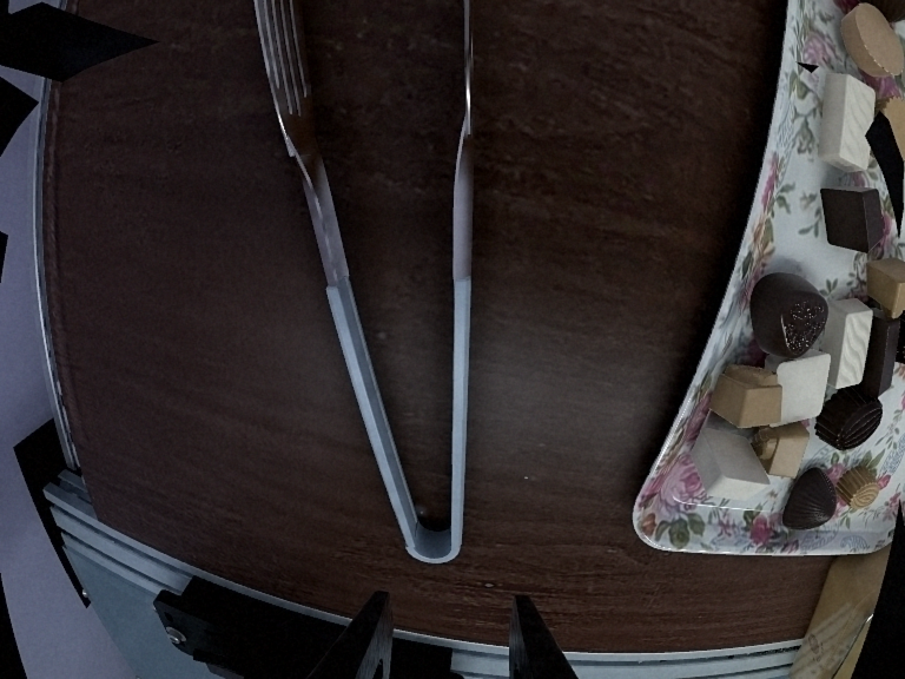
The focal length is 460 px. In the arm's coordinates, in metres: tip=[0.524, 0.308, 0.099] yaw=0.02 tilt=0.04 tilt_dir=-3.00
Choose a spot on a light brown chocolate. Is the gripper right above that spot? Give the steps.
Light brown chocolate: at (751, 403)
Where the gripper would land: (471, 413)
Gap right in the picture ≈ 0.098 m
Gap up in the picture ≈ 0.020 m
Picture right, in the arm's axes = (cos(yaw), sin(yaw)) = (cos(0.02), sin(0.02)) = (1.000, 0.020)
Picture up, in the arm's axes = (-sin(yaw), cos(yaw)) = (-0.020, 1.000)
Move = gap right × picture right + gap up × picture up = 0.098 × (1.000, 0.020) + 0.020 × (-0.020, 1.000) = (0.098, 0.022) m
New position = tip + move = (0.524, 0.308) + (0.098, 0.022) = (0.622, 0.330) m
Length of the move = √(0.098² + 0.022²) = 0.100 m
Lined up (within 0.02 m)? 0.100 ≥ 0.02, so no
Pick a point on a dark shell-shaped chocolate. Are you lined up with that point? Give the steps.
Dark shell-shaped chocolate: at (801, 506)
Where the gripper would land: (471, 413)
Gap right in the picture ≈ 0.159 m
Gap up in the picture ≈ -0.041 m
Picture right, in the arm's axes = (cos(yaw), sin(yaw)) = (cos(0.02), sin(0.02)) = (1.000, 0.020)
Picture up, in the arm's axes = (-sin(yaw), cos(yaw)) = (-0.020, 1.000)
Move = gap right × picture right + gap up × picture up = 0.159 × (1.000, 0.020) + (-0.041) × (-0.020, 1.000) = (0.160, -0.038) m
New position = tip + move = (0.524, 0.308) + (0.160, -0.038) = (0.684, 0.270) m
Length of the move = √(0.160² + (-0.038)²) = 0.164 m
Lined up (within 0.02 m)? 0.164 ≥ 0.02, so no
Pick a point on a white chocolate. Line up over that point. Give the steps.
White chocolate: at (846, 149)
Where the gripper would land: (471, 413)
Gap right in the picture ≈ 0.130 m
Gap up in the picture ≈ 0.112 m
Picture right, in the arm's axes = (cos(yaw), sin(yaw)) = (cos(0.02), sin(0.02)) = (1.000, 0.020)
Picture up, in the arm's axes = (-sin(yaw), cos(yaw)) = (-0.020, 1.000)
Move = gap right × picture right + gap up × picture up = 0.130 × (1.000, 0.020) + 0.112 × (-0.020, 1.000) = (0.128, 0.115) m
New position = tip + move = (0.524, 0.308) + (0.128, 0.115) = (0.652, 0.423) m
Length of the move = √(0.128² + 0.115²) = 0.172 m
Lined up before the move (within 0.02 m)? 0.172 ≥ 0.02, so no
